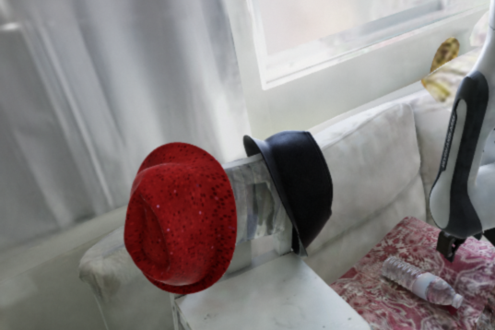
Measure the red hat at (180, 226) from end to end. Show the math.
Physical span ≈ 26.8 cm
Edge pixels: (170, 292), (194, 145)
Apparent span = √((194 − 170)² + (292 − 145)²) = 149 px
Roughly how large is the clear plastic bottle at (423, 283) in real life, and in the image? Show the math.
Physical span ≈ 17.4 cm
Edge pixels: (383, 264), (452, 298)
Apparent span = √((452 − 383)² + (298 − 264)²) = 77 px
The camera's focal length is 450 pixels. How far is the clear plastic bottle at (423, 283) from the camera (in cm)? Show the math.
Distance from the camera = focal length × physical span / apparent span = 450 × 17.4 / 77 = 101.7 cm
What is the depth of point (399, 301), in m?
1.045
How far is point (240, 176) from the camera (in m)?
0.778
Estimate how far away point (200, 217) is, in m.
0.723
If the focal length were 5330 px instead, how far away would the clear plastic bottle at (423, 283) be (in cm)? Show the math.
Distance from the camera = focal length × physical span / apparent span = 5330 × 17.4 / 77 = 1204.4 cm
